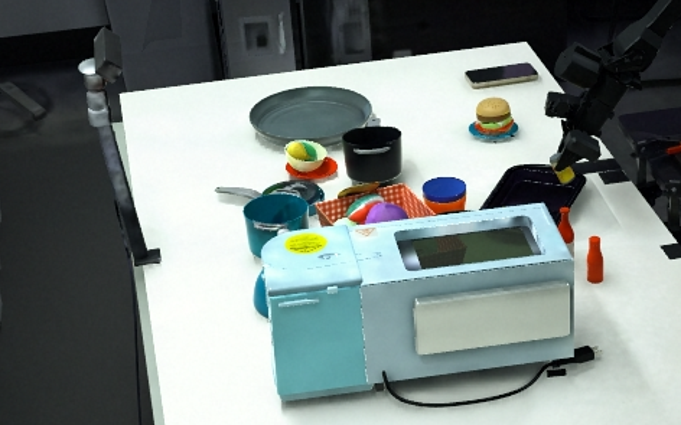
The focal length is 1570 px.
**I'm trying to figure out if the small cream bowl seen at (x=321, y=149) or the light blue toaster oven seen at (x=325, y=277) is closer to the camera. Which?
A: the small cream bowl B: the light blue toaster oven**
B

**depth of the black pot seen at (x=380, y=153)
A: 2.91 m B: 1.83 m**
A

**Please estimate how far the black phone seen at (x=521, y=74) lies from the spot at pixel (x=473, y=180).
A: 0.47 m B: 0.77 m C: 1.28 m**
A

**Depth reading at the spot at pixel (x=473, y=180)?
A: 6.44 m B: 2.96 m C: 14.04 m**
B

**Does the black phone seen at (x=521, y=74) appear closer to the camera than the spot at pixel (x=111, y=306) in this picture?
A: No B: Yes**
B

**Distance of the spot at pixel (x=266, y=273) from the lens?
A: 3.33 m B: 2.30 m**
B

